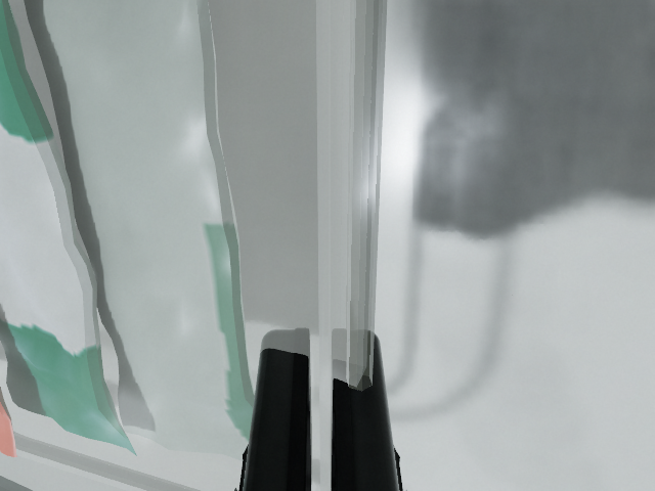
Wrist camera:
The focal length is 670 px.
Q1. quick check: point [473, 89] or point [294, 405] closer to cam?
A1. Point [294, 405]

Q2. Along the viewing direction, how far away is point [529, 138]? Roughly is fine.
A2. Around 11 cm

Q3. How far apart, point to point, are point [473, 89] and point [540, 320]? Roughly is fine.
A3. Around 5 cm

Q4. Estimate how far from the lens point [530, 205] is. Roughly is fine.
A4. Around 12 cm

